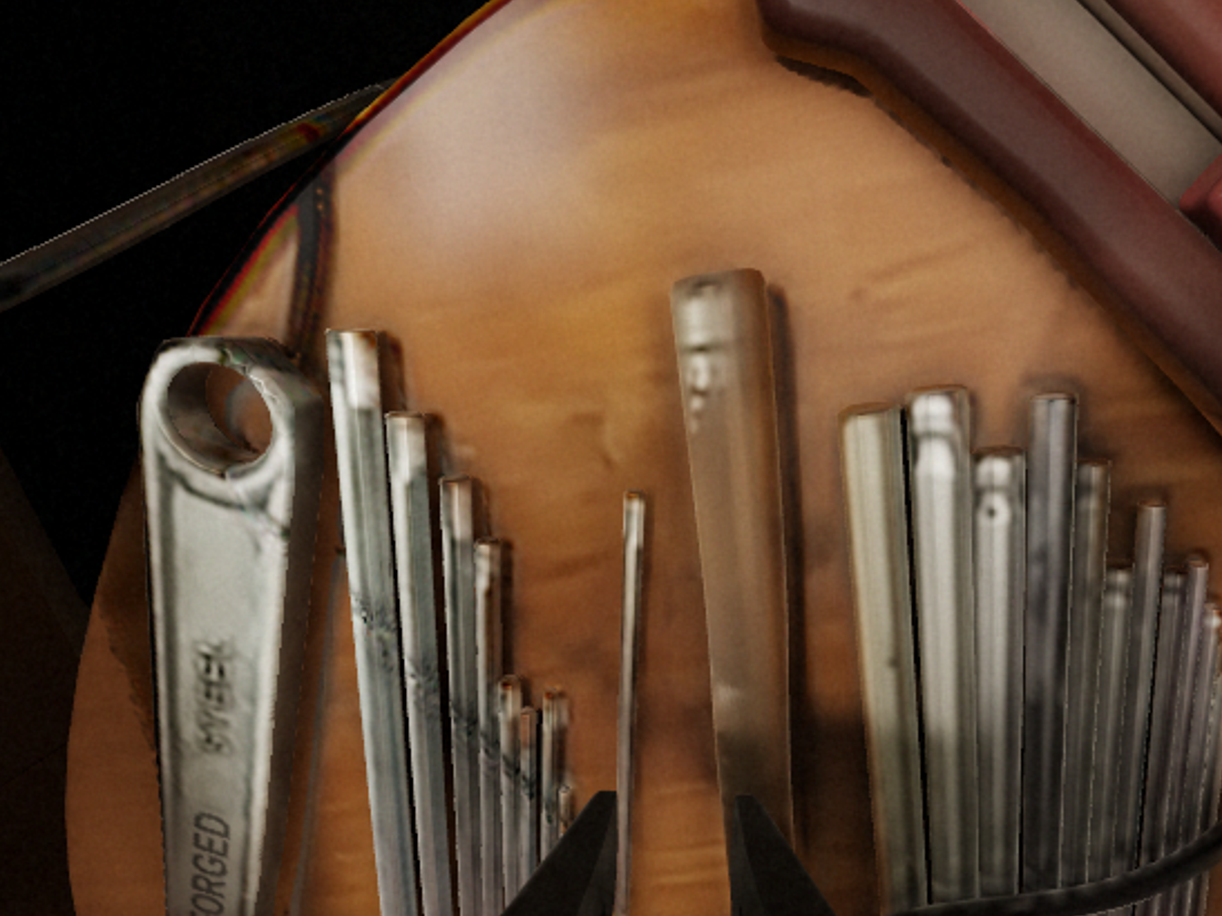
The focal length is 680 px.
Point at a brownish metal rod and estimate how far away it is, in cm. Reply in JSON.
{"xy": [715, 351], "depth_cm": 10.0}
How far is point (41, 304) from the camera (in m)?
0.495
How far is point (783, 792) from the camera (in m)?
0.129
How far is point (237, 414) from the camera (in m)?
0.124
